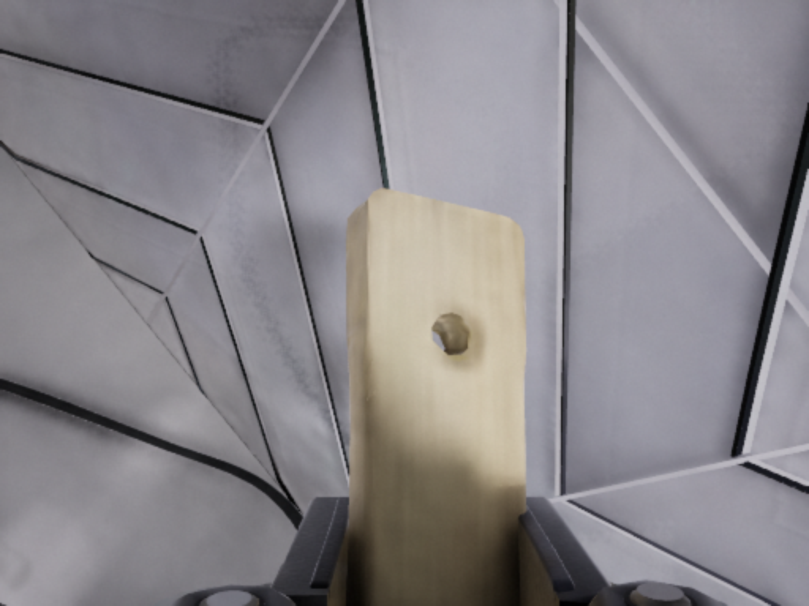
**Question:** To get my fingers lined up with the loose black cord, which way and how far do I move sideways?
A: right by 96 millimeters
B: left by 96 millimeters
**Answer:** B

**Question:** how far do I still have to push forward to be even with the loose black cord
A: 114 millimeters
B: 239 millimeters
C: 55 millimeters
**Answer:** B

